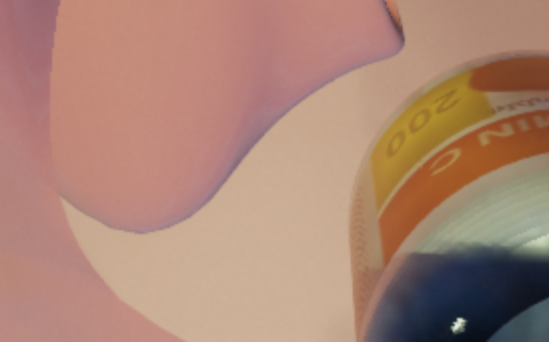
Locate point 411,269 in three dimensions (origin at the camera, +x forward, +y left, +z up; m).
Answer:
(0.170, -0.015, -0.011)

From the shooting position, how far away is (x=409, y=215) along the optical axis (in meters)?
0.18

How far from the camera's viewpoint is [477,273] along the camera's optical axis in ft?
0.54

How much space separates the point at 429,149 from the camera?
200mm

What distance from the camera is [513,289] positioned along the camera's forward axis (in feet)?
0.54

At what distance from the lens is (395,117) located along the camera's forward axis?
229mm

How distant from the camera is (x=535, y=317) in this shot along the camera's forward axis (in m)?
0.15

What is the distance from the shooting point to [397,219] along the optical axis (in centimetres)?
18.9

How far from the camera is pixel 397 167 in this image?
0.678ft

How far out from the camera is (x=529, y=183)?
167 millimetres
